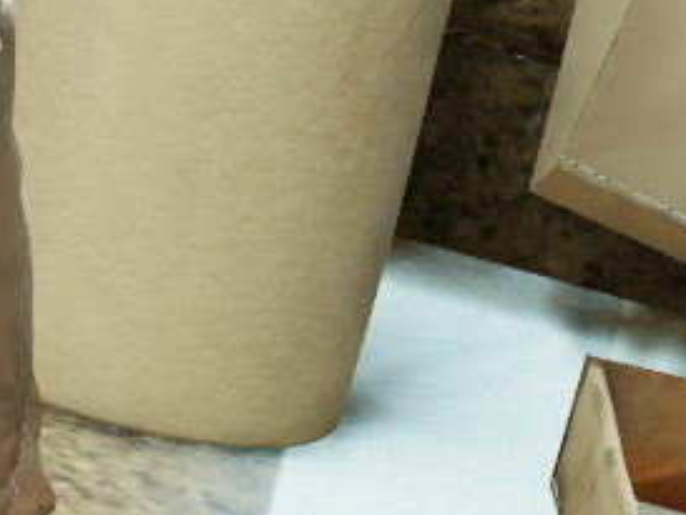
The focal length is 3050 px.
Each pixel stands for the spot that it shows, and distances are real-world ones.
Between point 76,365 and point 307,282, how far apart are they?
69 mm

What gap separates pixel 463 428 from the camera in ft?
3.121

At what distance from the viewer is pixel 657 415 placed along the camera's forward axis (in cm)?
90.9

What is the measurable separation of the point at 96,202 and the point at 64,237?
0.014 meters

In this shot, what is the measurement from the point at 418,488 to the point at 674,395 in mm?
88

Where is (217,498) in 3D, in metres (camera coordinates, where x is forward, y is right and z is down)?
(0.816, -0.034, 0.065)

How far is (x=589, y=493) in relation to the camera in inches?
32.72

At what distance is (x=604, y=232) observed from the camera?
3.921ft

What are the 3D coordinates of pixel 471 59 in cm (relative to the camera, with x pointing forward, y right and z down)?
(118.3, 5.0, -7.7)

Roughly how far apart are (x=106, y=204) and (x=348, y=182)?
0.224 feet

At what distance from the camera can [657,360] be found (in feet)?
3.653

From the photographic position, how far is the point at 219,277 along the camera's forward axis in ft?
2.761

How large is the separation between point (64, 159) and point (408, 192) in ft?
1.215

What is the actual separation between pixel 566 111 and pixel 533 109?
77mm

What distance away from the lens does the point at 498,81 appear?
1185 millimetres

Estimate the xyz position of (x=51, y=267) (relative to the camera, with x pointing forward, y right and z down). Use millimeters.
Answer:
(844, -81, 3)

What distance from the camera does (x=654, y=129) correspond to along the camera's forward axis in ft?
3.364

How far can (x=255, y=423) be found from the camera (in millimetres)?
861
